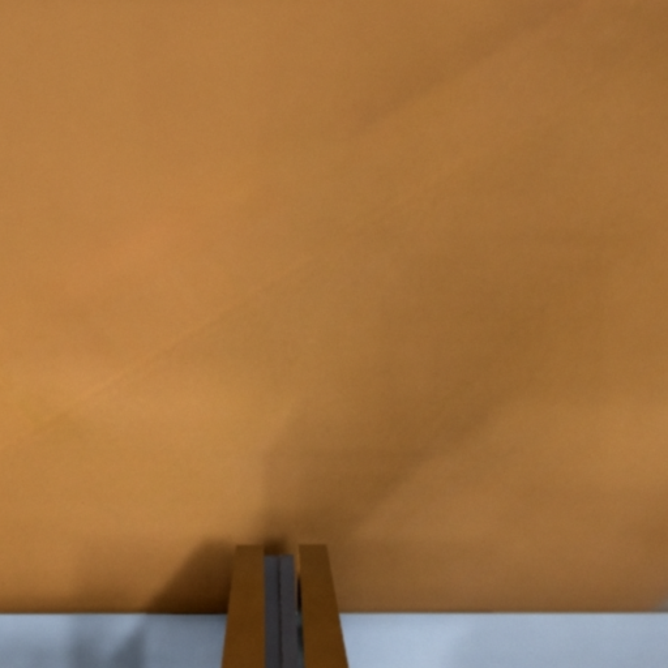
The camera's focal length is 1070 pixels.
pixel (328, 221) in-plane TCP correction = 0.6 cm to the right, 5.2 cm up
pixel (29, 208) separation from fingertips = 6.6 cm
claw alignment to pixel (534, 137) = 3.3 cm to the right, 6.4 cm up
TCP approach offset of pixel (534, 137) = 1.6 cm
